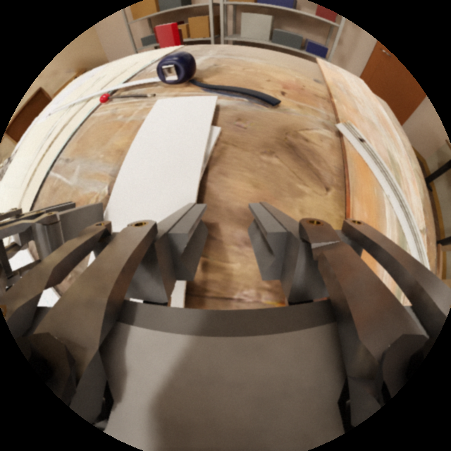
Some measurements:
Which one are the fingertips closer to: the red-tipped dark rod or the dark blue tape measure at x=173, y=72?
The dark blue tape measure.
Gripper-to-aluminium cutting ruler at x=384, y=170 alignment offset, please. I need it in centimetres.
Right 19.8 cm; up 5.5 cm.
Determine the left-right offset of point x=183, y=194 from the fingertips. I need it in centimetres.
Left 3.4 cm.
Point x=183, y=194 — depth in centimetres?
About 12.3 cm.
